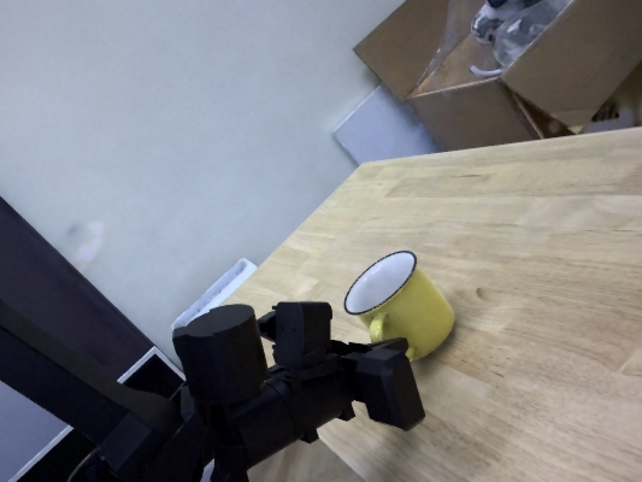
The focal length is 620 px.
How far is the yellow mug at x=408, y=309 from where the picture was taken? I'd say 0.64 meters.
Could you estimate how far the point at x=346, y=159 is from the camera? Close to 2.44 meters.
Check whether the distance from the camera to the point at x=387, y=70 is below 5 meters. yep
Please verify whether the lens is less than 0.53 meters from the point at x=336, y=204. nope
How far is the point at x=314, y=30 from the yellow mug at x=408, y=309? I'd say 1.93 meters.
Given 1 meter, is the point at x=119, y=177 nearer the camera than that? nope
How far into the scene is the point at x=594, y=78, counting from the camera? 1.86 meters from the camera.
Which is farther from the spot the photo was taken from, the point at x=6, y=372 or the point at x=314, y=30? That would be the point at x=314, y=30.
